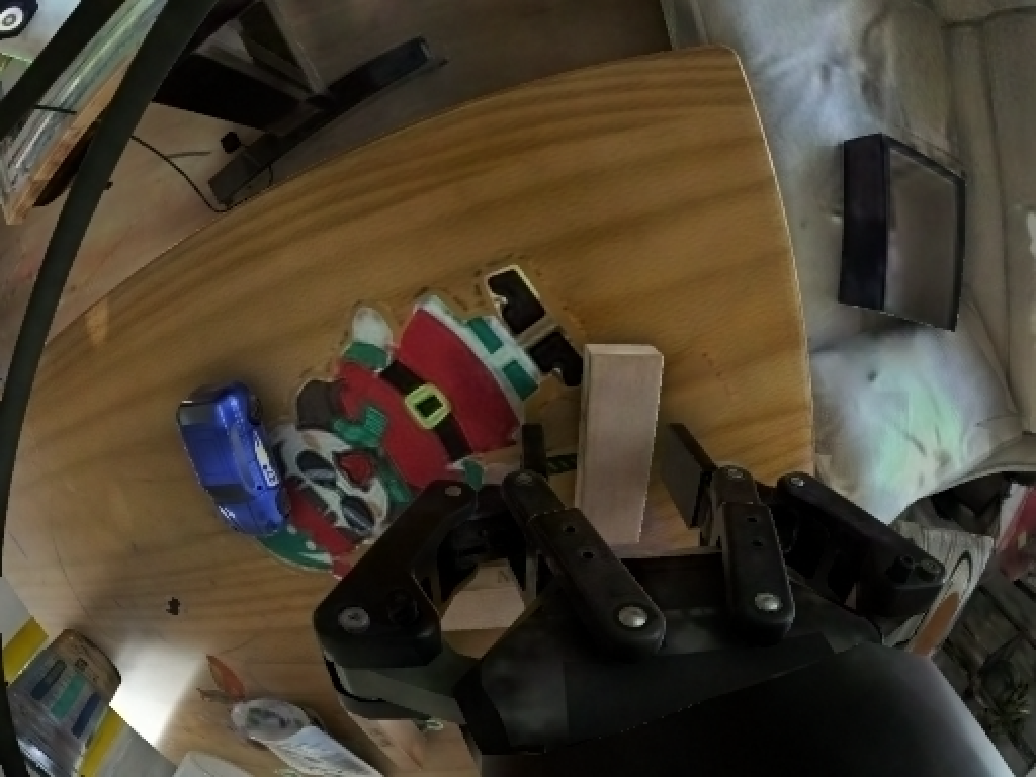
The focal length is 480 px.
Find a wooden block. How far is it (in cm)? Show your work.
Position in the image: (616, 405)
Opposite edges: (578, 442), (653, 446)
Apparent size = √((653 − 578)² + (446 − 442)²) = 75 px
Physical size ≈ 2.6 cm
Distance from the camera = focal length × physical size / apparent size = 480 × 2.6 / 75 = 16.6 cm
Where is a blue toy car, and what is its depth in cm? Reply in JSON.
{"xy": [253, 508], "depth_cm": 16.5}
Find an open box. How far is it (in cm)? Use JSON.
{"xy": [915, 229], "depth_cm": 57.4}
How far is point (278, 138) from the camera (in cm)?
86.7
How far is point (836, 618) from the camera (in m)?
0.072
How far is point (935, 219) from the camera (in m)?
0.564
